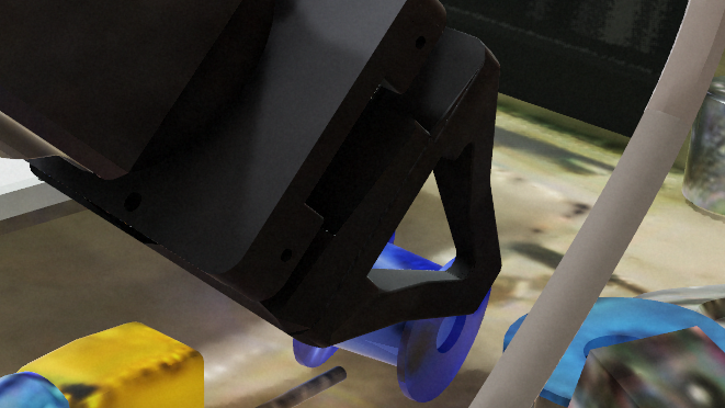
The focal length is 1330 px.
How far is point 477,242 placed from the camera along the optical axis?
11.91 inches

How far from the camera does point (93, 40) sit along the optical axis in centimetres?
20.5

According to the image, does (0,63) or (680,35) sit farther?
(0,63)

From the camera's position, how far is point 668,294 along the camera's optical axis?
1.198 ft

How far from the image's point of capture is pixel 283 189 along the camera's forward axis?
0.747ft

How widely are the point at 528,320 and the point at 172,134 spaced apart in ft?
0.394

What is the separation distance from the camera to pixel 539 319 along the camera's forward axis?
0.440 ft

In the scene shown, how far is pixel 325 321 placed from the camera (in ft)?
0.814

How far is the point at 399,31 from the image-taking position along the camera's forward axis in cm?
23.3

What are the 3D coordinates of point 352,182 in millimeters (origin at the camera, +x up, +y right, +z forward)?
(4, -2, 250)

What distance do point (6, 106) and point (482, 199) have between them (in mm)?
124

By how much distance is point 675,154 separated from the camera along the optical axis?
138 mm

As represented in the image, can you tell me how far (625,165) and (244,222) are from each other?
10.3cm

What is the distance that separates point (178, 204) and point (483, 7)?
0.324 meters

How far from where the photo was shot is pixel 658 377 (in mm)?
213

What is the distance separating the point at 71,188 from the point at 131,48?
0.176 ft

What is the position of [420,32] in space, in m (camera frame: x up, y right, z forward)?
(0.031, 0.010, 0.237)

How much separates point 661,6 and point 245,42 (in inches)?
11.31

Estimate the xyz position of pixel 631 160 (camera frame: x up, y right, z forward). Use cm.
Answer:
(0.4, 2.8, 13.8)
